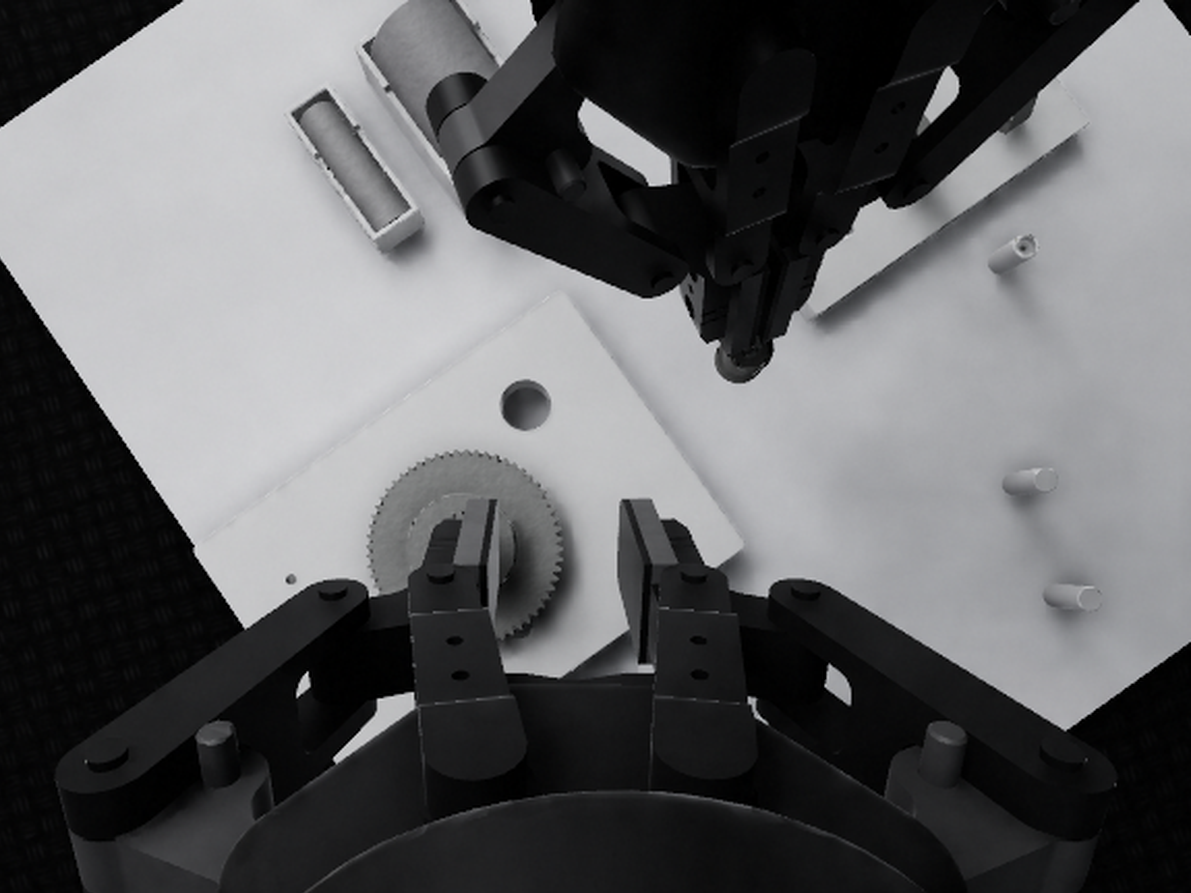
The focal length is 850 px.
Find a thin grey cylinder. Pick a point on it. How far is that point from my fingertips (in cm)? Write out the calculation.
Where the fingertips would meet: at (559, 548), depth ≈ 19.3 cm
Thin grey cylinder: at (324, 133), depth ≈ 28.8 cm
Ahead = object depth - fingertip depth = 28.8 - 19.3 = 9.5 cm
Right of the fingertips ≈ -7.6 cm
Down from the fingertips ≈ -13.4 cm
Straight-line distance = sqrt(ahead^2 + right^2 + down^2) = sqrt(9.5^2 + (-7.6)^2 + (-13.4)^2) = 18.1 cm
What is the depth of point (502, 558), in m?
0.258
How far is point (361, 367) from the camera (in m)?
0.297
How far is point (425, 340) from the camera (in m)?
0.297
